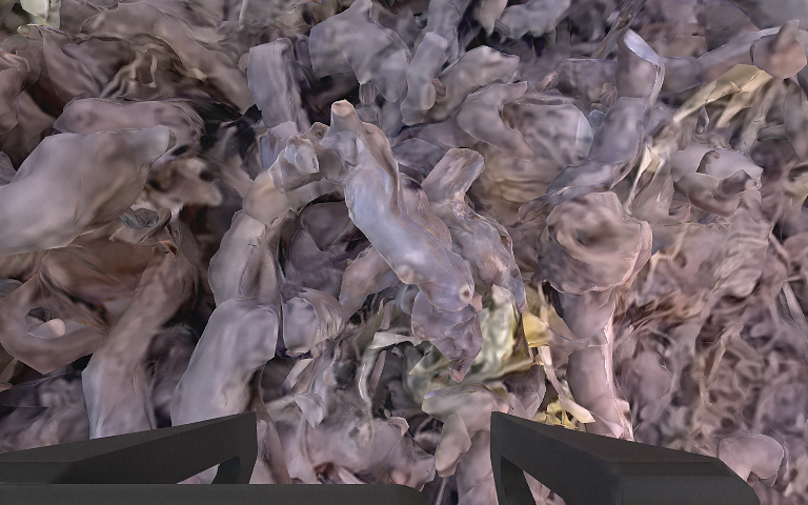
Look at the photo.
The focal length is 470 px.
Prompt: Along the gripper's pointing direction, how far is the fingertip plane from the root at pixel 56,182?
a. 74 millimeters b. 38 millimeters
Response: a

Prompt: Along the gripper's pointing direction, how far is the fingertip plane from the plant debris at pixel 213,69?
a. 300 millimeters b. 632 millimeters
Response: a

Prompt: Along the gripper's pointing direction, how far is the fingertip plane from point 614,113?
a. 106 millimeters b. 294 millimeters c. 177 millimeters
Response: b

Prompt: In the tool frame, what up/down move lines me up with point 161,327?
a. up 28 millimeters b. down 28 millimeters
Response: b

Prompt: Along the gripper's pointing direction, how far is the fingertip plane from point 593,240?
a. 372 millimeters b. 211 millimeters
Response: b

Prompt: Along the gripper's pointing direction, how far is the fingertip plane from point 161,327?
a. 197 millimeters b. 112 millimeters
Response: a

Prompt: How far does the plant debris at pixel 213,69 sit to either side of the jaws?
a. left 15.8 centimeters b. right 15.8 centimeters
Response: a

